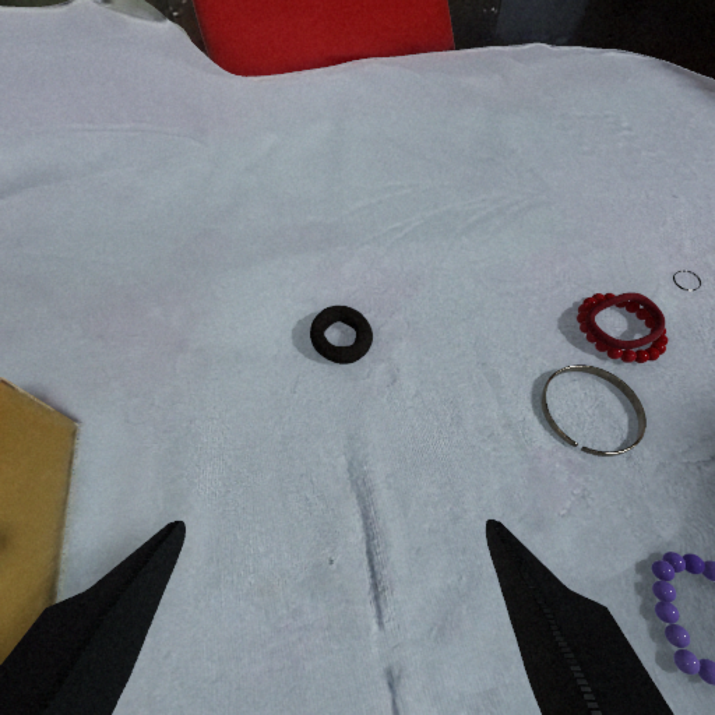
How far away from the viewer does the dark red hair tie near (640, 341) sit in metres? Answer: approximately 0.284 metres
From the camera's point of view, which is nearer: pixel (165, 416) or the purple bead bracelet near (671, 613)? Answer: the purple bead bracelet near (671, 613)
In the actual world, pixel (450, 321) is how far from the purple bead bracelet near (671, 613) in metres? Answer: approximately 0.208 metres
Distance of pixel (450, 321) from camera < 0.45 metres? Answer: yes
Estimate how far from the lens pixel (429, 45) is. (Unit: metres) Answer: approximately 0.682 metres
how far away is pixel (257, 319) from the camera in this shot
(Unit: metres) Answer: approximately 0.322 metres
